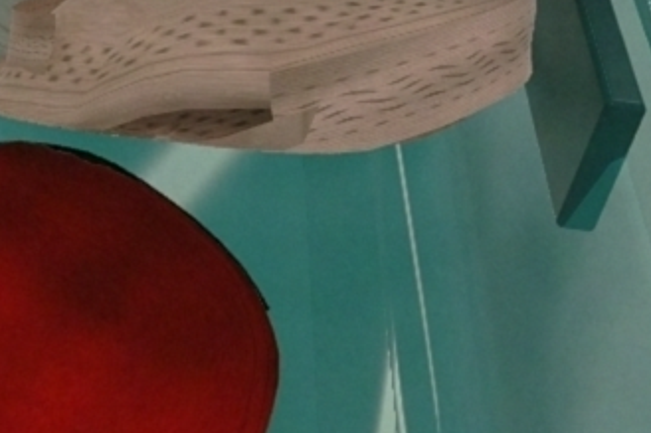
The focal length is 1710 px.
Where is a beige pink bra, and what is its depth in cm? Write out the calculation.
Location: (388, 14)
Edge pixels: (8, 45), (529, 51)
Size in pixels = sqrt((529 - 8)^2 + (51 - 45)^2) = 521 px
Real size: about 10.4 cm
Depth = focal length * real size / size in pixels = 1710 * 10.4 / 521 = 34.1 cm
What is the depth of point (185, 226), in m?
0.372
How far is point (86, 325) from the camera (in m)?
0.329
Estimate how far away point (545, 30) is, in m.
0.430
